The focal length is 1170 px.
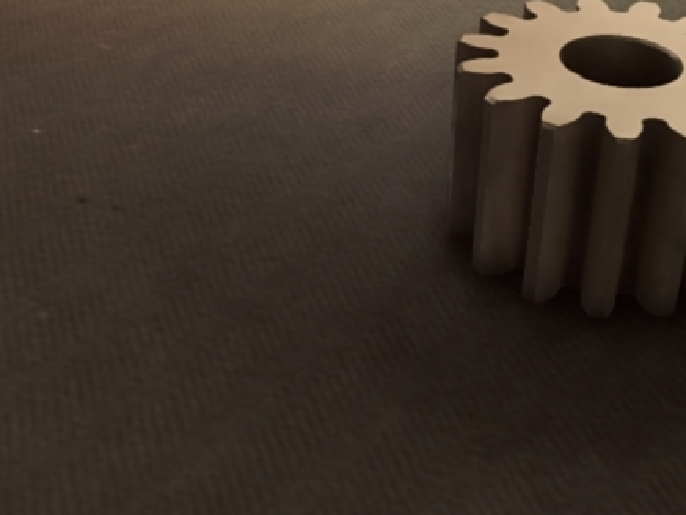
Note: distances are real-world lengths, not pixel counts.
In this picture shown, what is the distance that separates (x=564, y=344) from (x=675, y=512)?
0.027 metres

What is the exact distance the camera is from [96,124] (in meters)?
0.182

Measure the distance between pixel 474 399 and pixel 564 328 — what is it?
17 mm

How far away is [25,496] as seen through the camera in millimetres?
119

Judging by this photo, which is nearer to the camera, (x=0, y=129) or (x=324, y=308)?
(x=324, y=308)

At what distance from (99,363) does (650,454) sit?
6.2 cm

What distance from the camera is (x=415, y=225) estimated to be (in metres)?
0.159

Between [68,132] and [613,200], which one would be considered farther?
[68,132]

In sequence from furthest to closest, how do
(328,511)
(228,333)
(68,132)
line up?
1. (68,132)
2. (228,333)
3. (328,511)

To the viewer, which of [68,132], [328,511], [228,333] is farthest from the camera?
[68,132]

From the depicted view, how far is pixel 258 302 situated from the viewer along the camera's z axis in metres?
0.145

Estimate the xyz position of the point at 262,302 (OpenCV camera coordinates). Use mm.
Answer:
(-10, 5, 145)

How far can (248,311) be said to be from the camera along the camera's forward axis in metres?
0.144

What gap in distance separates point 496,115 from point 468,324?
0.026m

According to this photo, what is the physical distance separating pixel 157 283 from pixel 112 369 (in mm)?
17

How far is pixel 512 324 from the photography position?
142 millimetres

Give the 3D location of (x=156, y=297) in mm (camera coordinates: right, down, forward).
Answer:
(-23, 5, 146)

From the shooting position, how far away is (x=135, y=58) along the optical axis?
0.201 metres

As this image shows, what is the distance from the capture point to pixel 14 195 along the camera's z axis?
0.165m

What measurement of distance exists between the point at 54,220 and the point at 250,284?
3.1 cm

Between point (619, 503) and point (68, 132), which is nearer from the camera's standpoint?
point (619, 503)

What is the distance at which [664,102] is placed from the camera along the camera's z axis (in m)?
0.135

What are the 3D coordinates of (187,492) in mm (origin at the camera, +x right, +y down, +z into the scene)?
(-15, 23, 120)
